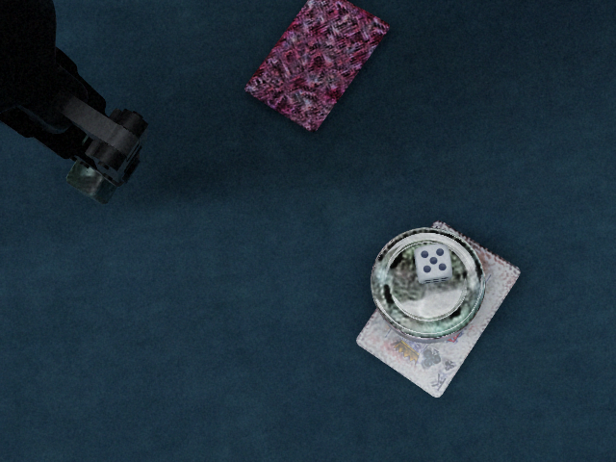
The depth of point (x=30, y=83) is 277 millimetres.
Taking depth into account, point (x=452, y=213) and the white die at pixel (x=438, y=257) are 68 millimetres apart.
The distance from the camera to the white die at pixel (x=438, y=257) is 369 millimetres.
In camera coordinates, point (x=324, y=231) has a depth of 437 millimetres.
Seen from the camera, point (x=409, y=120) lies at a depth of 447 millimetres.
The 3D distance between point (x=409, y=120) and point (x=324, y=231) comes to 86 millimetres.
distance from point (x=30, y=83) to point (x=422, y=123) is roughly 243 millimetres
